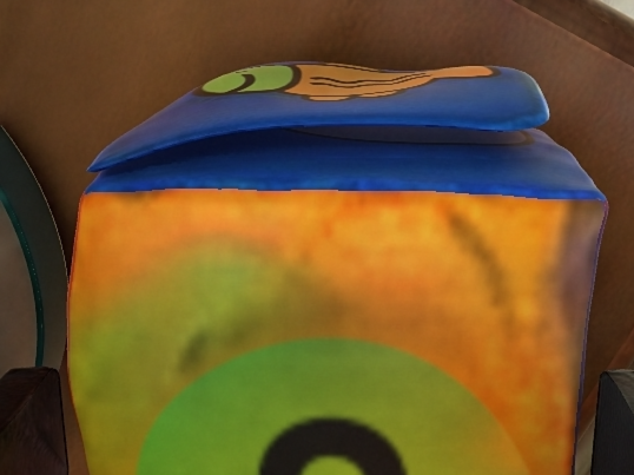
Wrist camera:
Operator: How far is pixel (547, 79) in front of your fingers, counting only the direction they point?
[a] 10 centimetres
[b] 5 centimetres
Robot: b
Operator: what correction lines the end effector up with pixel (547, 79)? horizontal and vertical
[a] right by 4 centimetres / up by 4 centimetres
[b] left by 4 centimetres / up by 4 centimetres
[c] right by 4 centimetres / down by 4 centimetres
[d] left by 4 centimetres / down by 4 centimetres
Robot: a
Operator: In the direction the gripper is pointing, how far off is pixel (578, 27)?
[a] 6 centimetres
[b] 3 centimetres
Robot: a
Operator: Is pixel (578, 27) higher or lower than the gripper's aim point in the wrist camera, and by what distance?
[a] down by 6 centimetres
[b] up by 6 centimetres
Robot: b
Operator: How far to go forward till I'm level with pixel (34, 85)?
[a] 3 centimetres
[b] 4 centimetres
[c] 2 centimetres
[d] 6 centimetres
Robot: d
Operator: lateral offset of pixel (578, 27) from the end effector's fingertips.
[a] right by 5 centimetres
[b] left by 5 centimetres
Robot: a
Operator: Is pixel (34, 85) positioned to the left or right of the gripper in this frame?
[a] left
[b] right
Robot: a
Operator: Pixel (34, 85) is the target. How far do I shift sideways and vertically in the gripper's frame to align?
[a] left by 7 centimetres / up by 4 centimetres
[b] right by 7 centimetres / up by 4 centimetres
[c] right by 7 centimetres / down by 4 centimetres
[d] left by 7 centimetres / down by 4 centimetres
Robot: a
